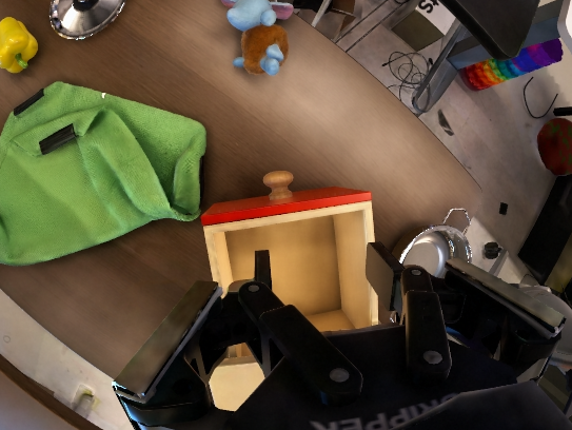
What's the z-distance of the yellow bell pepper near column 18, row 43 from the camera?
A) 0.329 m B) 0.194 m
B) 0.194 m
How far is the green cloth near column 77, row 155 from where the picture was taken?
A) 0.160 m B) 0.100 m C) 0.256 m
C) 0.256 m
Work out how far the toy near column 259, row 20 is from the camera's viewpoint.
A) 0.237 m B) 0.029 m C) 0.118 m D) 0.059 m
A) 0.237 m
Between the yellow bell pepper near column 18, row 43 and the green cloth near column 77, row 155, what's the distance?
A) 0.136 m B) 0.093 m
A) 0.136 m
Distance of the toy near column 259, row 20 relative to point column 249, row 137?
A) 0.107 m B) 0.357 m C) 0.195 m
A) 0.107 m
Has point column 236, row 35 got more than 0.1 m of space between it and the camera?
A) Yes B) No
A) Yes
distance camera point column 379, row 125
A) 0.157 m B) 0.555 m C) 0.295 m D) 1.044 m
C) 0.295 m
